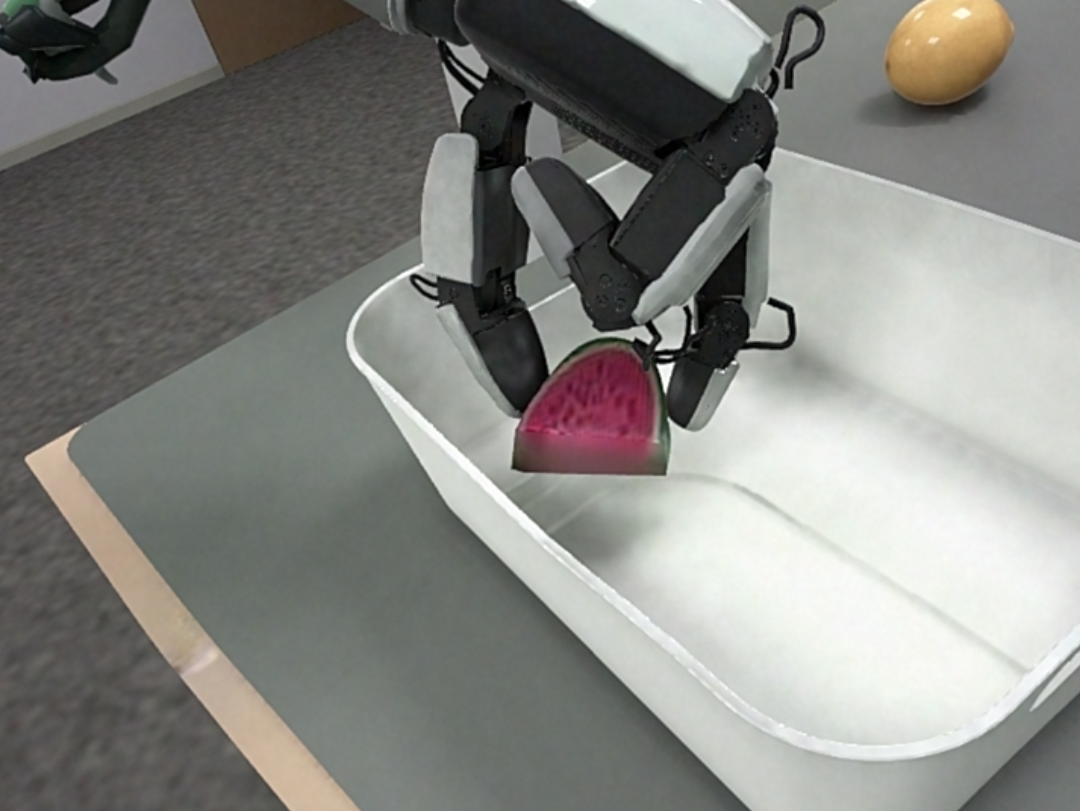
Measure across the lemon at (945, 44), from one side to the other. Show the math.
Real size ≈ 6.8 cm
Opposite edges: (911, 10), (984, 83)
Size in pixels = √((984 - 911)² + (83 - 10)²) = 103 px
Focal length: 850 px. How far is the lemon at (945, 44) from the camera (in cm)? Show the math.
Distance = focal length · real size / size in pixels = 850 · 6.8 / 103 = 56.1 cm
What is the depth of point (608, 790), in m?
0.285
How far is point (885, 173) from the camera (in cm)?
53.8
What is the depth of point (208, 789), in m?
1.221
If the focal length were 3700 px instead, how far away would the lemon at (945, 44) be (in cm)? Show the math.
Distance = focal length · real size / size in pixels = 3700 · 6.8 / 103 = 244.3 cm
